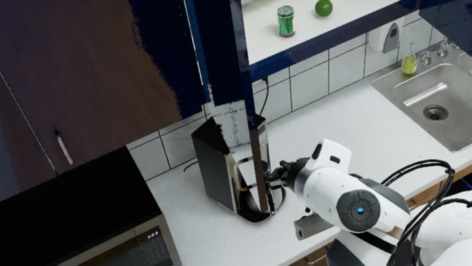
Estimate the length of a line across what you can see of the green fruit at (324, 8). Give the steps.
Actual span: about 6.0 cm
Endpoints: (314, 8), (332, 8)
Span in the image = 332 - 314 = 18 px
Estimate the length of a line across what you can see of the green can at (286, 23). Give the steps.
Actual span: about 10.2 cm
Endpoints: (285, 5), (287, 38)
Span in the image = sqrt((287 - 285)^2 + (38 - 5)^2) = 33 px
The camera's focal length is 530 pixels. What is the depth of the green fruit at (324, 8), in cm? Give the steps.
Distance from the camera = focal length * actual span / span in the image = 530 * 6.0 / 18 = 176.7 cm
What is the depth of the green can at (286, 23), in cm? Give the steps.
Distance from the camera = focal length * actual span / span in the image = 530 * 10.2 / 33 = 163.8 cm
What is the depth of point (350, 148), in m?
2.197
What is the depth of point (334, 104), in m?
2.398
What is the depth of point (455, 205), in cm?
137.9
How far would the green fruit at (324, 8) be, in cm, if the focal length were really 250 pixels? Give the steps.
Distance from the camera = focal length * actual span / span in the image = 250 * 6.0 / 18 = 83.3 cm
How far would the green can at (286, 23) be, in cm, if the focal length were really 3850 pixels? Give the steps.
Distance from the camera = focal length * actual span / span in the image = 3850 * 10.2 / 33 = 1190.0 cm
